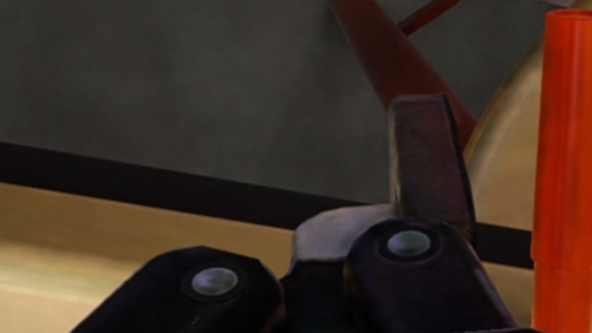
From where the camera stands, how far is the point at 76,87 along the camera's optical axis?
1.194 m

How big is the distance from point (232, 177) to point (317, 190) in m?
0.081

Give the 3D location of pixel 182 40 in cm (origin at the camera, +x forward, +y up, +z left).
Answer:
(117.7, 11.4, 10.3)

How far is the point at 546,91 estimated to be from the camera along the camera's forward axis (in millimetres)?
192

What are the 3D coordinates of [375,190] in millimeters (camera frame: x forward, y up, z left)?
(1208, -23, -74)

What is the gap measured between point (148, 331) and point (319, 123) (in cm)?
108.4

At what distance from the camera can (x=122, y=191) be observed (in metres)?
0.300

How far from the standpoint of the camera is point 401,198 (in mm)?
138

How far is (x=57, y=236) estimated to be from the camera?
0.221 metres

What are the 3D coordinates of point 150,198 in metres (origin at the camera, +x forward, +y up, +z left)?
(0.299, -0.007, 0.033)

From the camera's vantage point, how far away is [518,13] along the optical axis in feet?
3.788

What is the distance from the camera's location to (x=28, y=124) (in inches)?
47.47

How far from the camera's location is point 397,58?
0.821 m

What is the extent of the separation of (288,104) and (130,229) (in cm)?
96.1

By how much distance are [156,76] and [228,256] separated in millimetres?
1077

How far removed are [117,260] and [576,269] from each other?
7.5cm

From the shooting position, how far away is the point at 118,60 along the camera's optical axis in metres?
1.185
